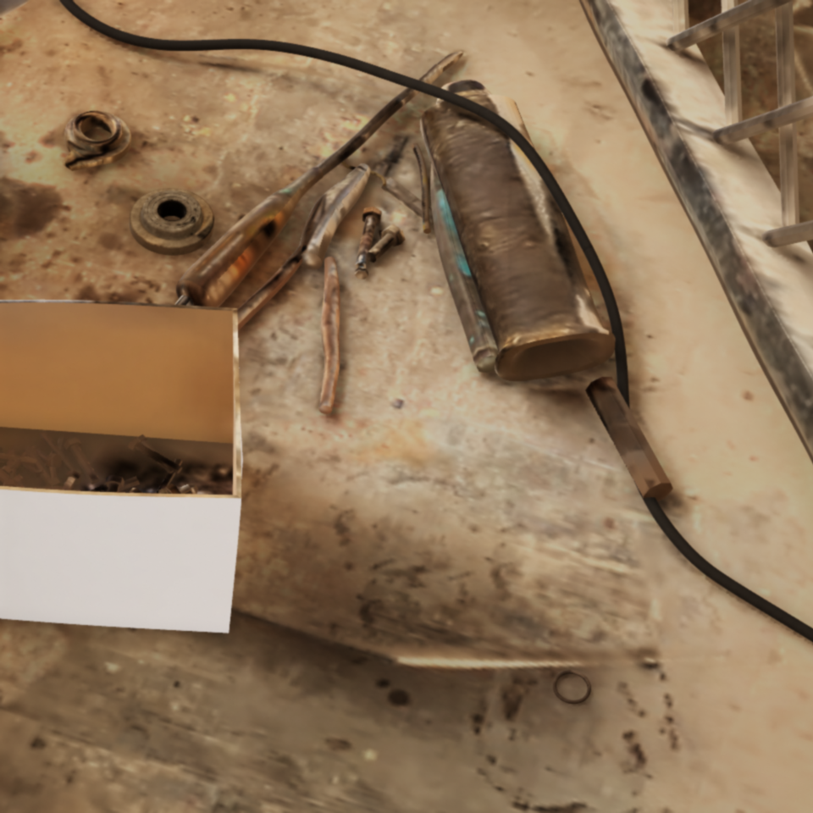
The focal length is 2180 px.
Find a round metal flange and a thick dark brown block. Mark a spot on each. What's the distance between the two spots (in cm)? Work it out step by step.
Round metal flange: pixel (201, 222), depth ≈ 151.1 cm
Thick dark brown block: pixel (506, 201), depth ≈ 152.1 cm
Difference across the image ≈ 21.2 cm
Depth difference = 152.1 - 151.1 = 1.0 cm
Straight-line distance = √(difference across the image² + depth difference²) = √(21.2² + 1.0²) = 21.2 cm
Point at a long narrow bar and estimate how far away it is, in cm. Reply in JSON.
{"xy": [481, 332], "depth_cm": 146.8}
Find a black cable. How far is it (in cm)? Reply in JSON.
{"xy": [136, 40], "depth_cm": 161.4}
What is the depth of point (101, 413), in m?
1.356
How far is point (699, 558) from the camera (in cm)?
138.9
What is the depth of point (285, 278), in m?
1.489
